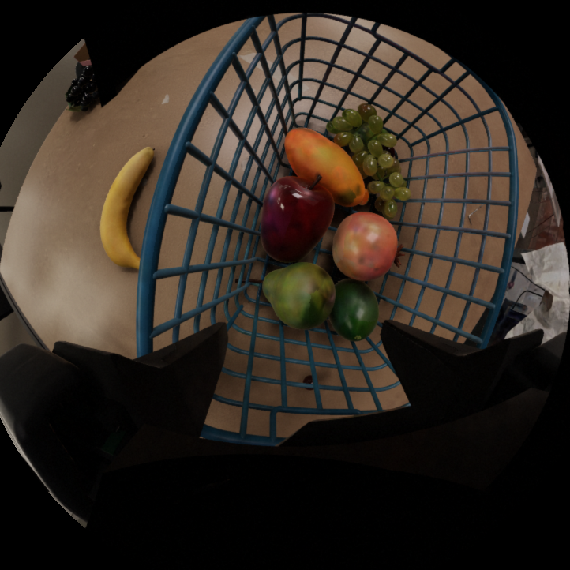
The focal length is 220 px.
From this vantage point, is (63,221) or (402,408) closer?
(402,408)

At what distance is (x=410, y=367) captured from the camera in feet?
0.257

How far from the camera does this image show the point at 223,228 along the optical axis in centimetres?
25.1

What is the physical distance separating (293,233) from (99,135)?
13.47 inches

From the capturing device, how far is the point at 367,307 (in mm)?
211

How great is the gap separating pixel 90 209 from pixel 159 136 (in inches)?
5.67

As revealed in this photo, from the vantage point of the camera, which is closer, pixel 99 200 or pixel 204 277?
pixel 204 277

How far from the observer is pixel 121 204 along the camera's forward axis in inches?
7.95

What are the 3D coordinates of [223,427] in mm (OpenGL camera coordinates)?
(-106, -241, -311)

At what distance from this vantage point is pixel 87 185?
0.685 feet

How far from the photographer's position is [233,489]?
15mm

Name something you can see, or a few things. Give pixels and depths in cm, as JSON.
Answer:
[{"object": "green pear", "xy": [299, 297], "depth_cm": 19.7}, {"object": "green grapes", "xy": [360, 139], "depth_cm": 19.8}, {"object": "dark red apple", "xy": [307, 207], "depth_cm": 17.7}, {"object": "pink pomegranate", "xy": [354, 255], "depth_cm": 20.3}, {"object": "blue basket", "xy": [148, 303], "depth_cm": 8.7}, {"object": "orange fruit", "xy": [345, 190], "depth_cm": 20.4}]

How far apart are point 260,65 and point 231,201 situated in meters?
0.222

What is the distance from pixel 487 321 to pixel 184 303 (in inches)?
12.77

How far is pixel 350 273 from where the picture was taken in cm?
22.0

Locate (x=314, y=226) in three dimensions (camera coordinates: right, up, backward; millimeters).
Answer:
(26, 51, -189)

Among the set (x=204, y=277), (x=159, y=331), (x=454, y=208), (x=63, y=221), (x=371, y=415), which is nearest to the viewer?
(x=371, y=415)

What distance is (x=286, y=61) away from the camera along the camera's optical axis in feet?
0.675
